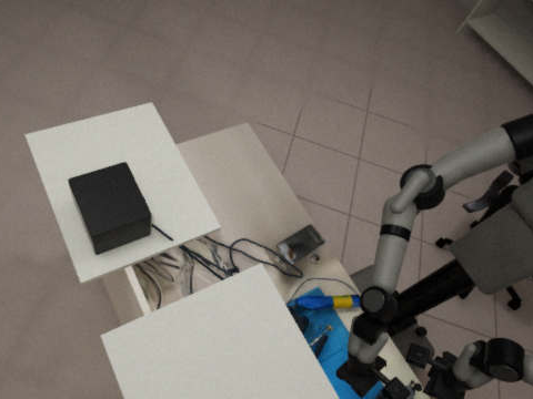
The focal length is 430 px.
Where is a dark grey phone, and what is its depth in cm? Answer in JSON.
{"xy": [307, 244], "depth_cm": 129.1}
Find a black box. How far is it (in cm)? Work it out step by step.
Location: (127, 213)
Endpoints: (97, 169), (127, 243)
Apparent size = sqrt((127 - 97)^2 + (243 - 169)^2) = 80 px
True size ≈ 17.4 cm
Depth = focal length * true size / apparent size = 430 * 17.4 / 80 = 93.5 cm
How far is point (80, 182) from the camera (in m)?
0.90
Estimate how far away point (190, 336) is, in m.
0.88
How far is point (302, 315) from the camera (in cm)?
116.6
